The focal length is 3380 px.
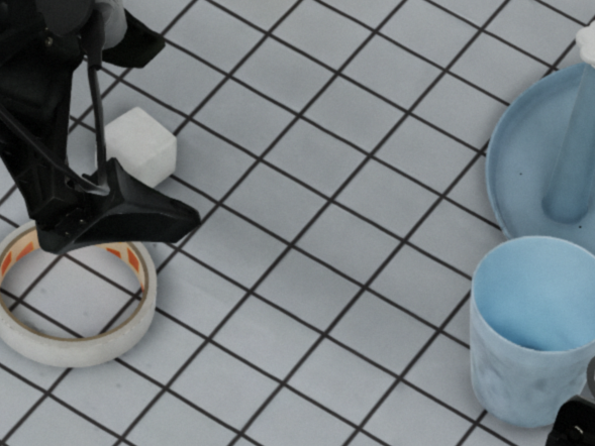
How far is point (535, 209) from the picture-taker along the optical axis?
1.853m

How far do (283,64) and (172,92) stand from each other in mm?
67

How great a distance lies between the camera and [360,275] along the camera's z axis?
1.819 meters

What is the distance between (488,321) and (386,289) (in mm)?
71

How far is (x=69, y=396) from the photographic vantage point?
5.767ft

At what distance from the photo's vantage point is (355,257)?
1.827 metres

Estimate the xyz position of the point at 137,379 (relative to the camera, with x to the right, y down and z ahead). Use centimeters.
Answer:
(-8.3, 8.2, 176.7)

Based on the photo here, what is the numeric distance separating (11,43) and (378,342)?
352mm

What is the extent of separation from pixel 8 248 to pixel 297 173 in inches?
6.81

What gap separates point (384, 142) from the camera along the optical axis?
1879 millimetres

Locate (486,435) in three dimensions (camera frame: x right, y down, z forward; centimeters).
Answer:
(9.8, 11.1, 176.1)

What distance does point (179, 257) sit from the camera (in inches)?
71.56

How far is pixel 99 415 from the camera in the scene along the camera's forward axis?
175.2cm

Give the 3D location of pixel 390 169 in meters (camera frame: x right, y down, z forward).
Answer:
(0.051, -0.030, 1.867)

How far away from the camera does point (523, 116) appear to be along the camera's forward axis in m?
1.894

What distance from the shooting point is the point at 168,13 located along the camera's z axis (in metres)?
1.925
